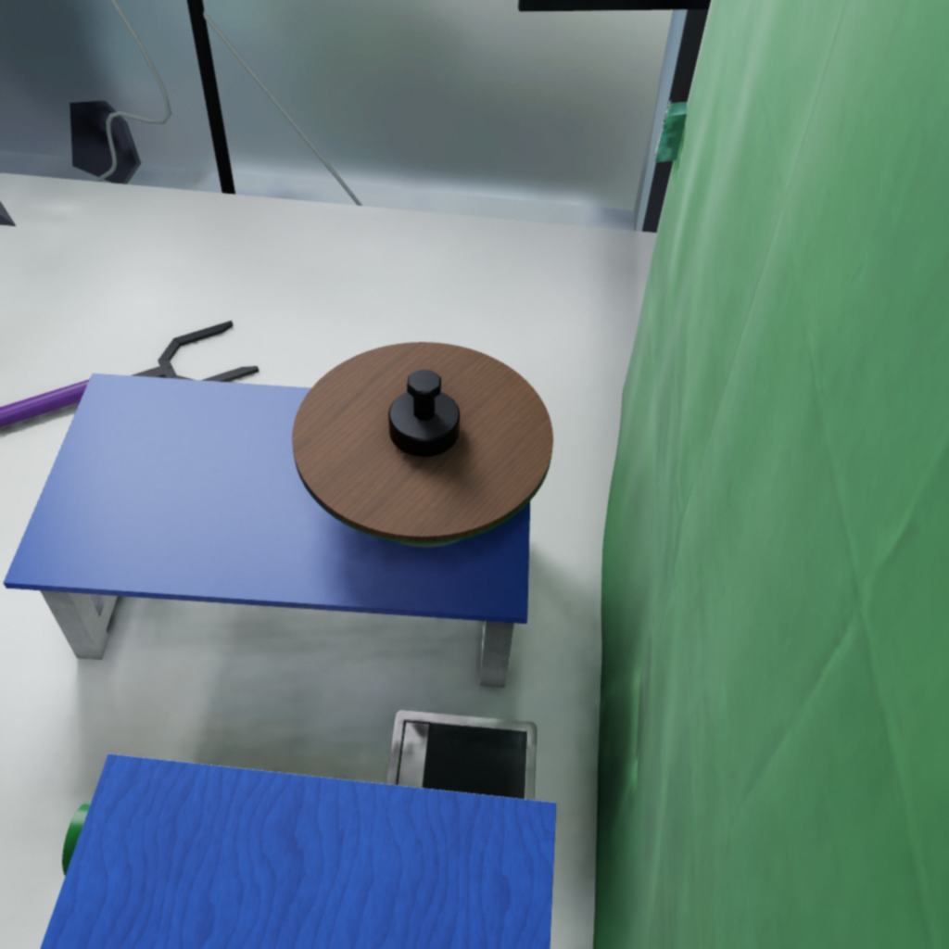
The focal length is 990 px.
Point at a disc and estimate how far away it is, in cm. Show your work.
Position in the image: (337, 436)
Endpoints: (292, 442), (553, 442)
Span in the image = 553 − 292 = 261 px
Actual span ≈ 15.5 cm
Depth = focal length × actual span / span in the image = 990 × 15.5 / 261 = 58.8 cm
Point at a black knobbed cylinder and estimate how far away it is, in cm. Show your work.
Position in the image: (425, 412)
Endpoints: (423, 370), (423, 456)
Span in the image = 456 − 370 = 86 px
Actual span ≈ 5.1 cm
Depth = focal length × actual span / span in the image = 990 × 5.1 / 86 = 58.7 cm
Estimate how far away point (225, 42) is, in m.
1.067
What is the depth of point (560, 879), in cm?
60.8
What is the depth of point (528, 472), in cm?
57.9
